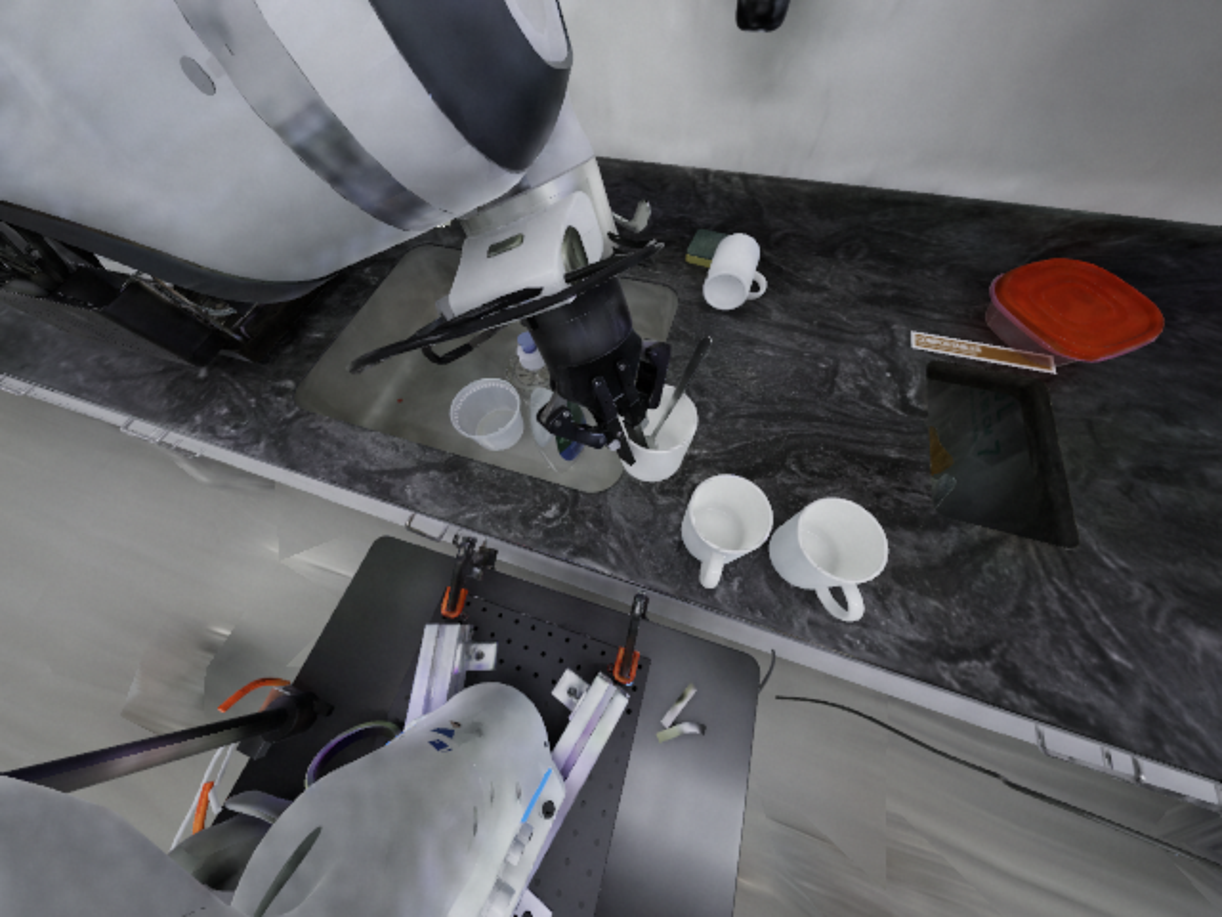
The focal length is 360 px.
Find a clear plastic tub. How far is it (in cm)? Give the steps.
Location: (487, 398)
Edges: (486, 378), (486, 448)
Apparent size = 448 − 378 = 70 px
Physical size ≈ 12.5 cm
Depth = focal length × physical size / apparent size = 360 × 12.5 / 70 = 64.3 cm
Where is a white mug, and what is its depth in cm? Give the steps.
Location: (724, 285)
Edges: (708, 271), (758, 271)
Apparent size = 758 − 708 = 50 px
Physical size ≈ 7.6 cm
Depth = focal length × physical size / apparent size = 360 × 7.6 / 50 = 54.7 cm
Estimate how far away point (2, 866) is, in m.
0.105
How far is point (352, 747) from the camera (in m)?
0.453
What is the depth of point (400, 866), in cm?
16.3
